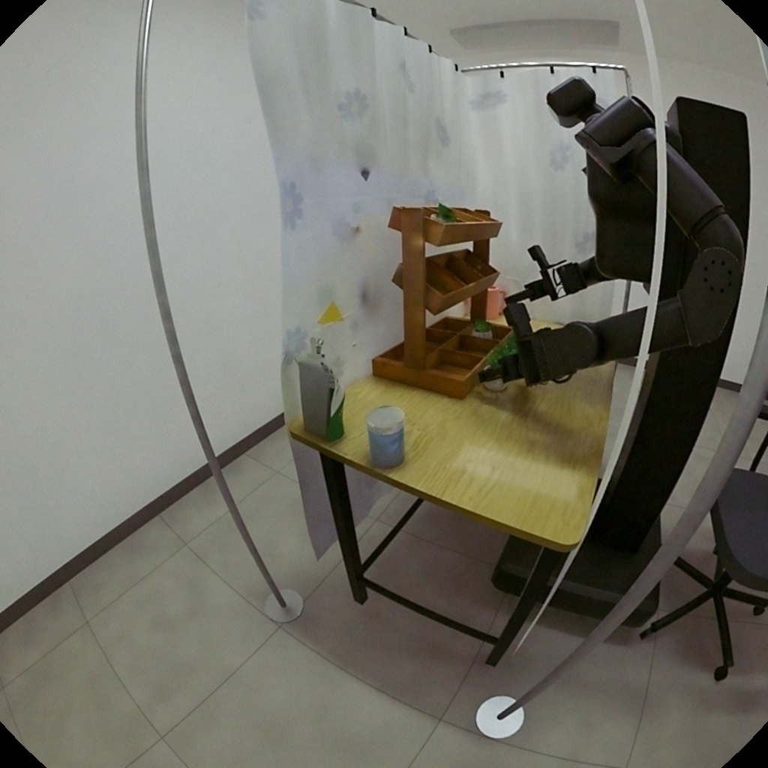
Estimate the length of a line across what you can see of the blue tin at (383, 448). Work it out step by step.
Physical size: about 6.0 cm
Endpoints: (369, 449), (404, 447)
Size in the image = sqrt((404 - 369)^2 + (449 - 447)^2) = 35 px
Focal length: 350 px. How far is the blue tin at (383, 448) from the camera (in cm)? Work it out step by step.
Distance from the camera = focal length * physical size / size in the image = 350 * 6.0 / 35 = 60.0 cm
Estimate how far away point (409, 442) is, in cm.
65.7
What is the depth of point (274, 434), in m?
1.992
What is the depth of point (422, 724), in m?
0.647
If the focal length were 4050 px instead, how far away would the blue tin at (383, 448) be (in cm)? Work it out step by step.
Distance from the camera = focal length * physical size / size in the image = 4050 * 6.0 / 35 = 694.3 cm
